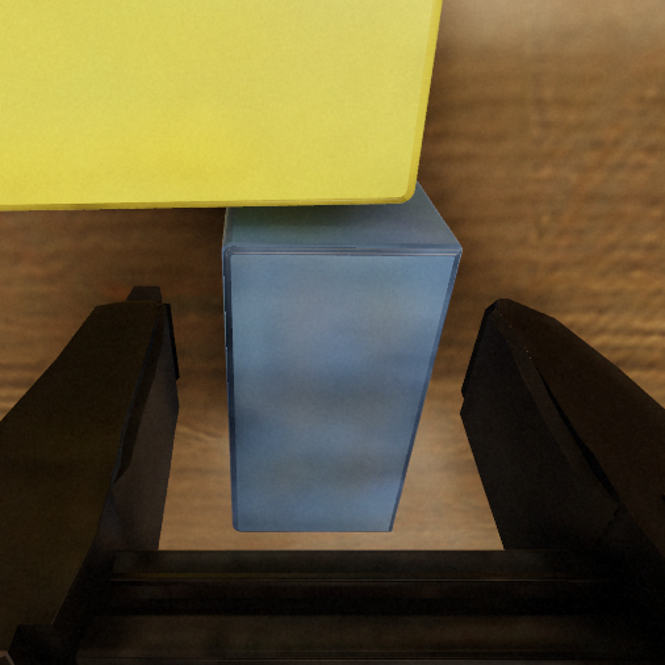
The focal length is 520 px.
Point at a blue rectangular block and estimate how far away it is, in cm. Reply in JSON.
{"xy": [302, 402], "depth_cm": 7.6}
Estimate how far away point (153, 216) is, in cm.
9.3
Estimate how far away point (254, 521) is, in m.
0.092
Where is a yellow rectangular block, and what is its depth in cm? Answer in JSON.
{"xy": [289, 101], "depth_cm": 5.4}
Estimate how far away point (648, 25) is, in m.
0.077
